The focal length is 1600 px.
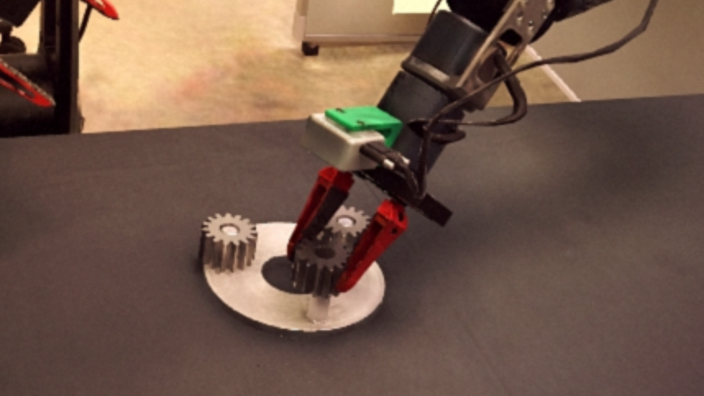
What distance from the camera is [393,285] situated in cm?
122.9

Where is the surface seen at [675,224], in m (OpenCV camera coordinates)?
(0.273, 0.022, 1.366)

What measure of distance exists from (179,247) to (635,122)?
0.499 metres

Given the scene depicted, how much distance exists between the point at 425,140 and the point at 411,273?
0.260 metres

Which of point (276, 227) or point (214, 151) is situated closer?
point (276, 227)

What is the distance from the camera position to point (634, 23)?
2.433m

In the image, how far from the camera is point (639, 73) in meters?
2.430

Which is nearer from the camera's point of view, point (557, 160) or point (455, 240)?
point (455, 240)

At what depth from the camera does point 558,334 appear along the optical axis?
1.208m

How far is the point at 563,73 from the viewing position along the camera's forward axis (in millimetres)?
2645

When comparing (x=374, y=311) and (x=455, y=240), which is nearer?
(x=374, y=311)

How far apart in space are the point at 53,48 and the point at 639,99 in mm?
603

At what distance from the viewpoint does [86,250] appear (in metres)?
1.208

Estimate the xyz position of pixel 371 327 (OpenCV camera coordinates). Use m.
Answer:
(0.014, 0.095, 1.180)

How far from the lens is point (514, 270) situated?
50.04 inches

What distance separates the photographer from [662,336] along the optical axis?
1.226m

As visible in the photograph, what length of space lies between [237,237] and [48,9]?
1.848ft
